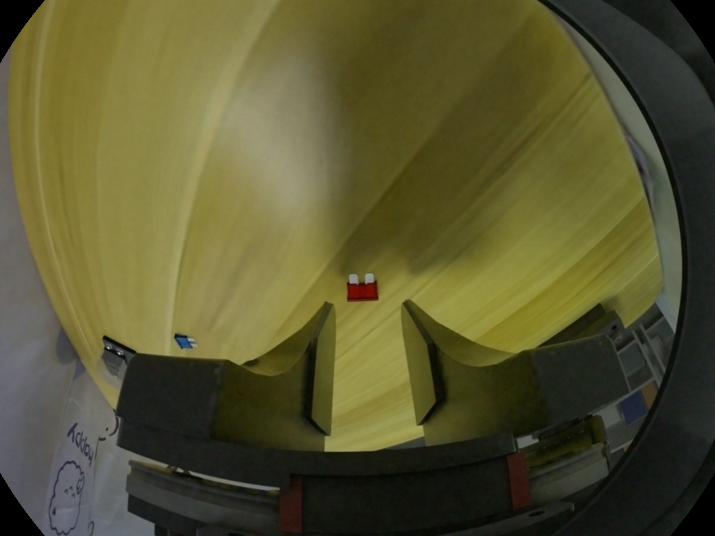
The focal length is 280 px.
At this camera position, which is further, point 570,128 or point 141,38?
point 570,128

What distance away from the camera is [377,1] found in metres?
0.072

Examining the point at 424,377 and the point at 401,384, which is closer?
the point at 424,377

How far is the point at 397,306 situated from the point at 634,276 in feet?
0.742

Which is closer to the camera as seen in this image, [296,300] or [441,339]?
[441,339]

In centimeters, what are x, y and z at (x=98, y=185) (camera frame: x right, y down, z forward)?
(-15.7, -5.0, 11.6)

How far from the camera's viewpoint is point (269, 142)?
0.112 metres

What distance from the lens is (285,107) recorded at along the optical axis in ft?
0.334

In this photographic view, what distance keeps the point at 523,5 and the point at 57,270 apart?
0.384 m

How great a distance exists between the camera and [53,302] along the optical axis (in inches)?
7.83

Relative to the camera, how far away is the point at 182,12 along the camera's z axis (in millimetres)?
66

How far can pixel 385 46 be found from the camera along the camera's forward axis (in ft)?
0.279

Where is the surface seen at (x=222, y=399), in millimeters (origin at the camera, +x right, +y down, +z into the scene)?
(-19, 18, 33)

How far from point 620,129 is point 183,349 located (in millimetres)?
378

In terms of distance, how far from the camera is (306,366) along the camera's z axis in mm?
87

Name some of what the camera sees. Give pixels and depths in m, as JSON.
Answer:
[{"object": "red fuse", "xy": [367, 292], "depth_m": 0.172}, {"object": "clear box", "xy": [113, 377], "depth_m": 0.227}]

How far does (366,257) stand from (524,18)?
145mm

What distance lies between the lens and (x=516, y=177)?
12.2cm
